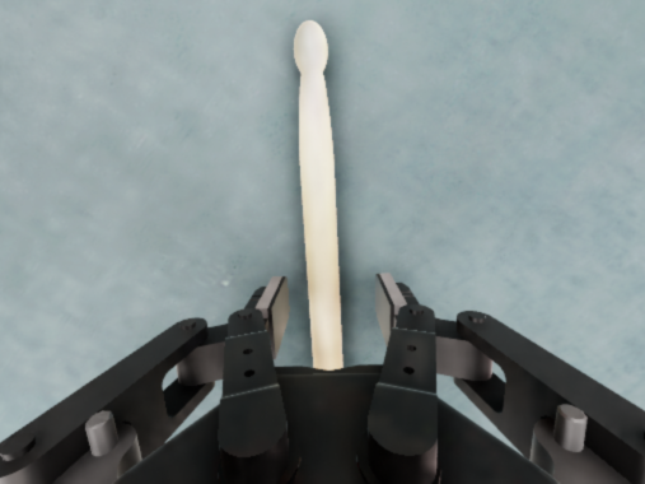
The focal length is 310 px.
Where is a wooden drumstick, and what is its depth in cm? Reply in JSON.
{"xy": [323, 250], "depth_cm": 14.7}
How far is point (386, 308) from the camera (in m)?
0.12
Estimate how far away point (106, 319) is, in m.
0.18
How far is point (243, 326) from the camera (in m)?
0.10
